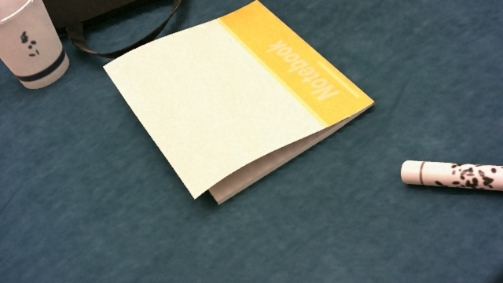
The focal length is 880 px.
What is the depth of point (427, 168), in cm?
60.8
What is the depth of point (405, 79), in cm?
70.6
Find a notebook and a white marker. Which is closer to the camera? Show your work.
Notebook: pixel (273, 99), depth ≈ 72.1 cm
White marker: pixel (482, 181), depth ≈ 58.8 cm
Comparison: 58.8 < 72.1
Answer: white marker
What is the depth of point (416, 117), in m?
0.67
